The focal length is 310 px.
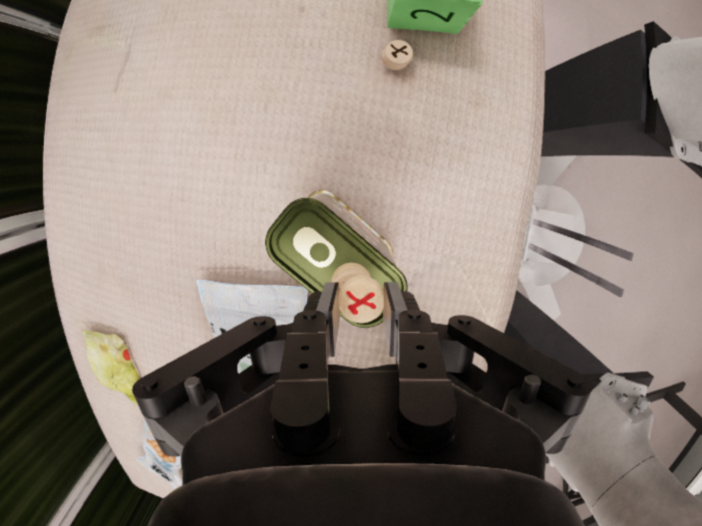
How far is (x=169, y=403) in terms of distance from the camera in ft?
0.23

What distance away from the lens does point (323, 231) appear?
0.626 ft

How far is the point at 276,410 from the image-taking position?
57 mm

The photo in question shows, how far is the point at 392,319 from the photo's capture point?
0.12 metres

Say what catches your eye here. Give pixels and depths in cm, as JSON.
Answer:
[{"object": "yellow green snack bag", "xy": [117, 359], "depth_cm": 31.4}]

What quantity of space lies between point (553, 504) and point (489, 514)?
12 mm

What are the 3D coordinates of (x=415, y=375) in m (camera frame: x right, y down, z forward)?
(0.016, 0.028, 0.072)

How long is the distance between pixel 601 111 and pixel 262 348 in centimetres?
50.1

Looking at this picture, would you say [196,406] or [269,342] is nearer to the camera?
[196,406]

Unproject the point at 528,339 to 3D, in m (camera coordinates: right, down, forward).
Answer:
(0.300, 0.131, 0.458)

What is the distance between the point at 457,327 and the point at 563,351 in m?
0.47

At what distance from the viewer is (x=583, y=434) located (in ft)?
0.92

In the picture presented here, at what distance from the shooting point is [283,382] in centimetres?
6.7

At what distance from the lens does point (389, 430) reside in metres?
0.06

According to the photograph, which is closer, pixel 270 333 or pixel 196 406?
pixel 196 406

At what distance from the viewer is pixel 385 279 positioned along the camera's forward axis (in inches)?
7.83

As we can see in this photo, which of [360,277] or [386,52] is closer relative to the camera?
[360,277]

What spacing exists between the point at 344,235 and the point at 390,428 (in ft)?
0.46
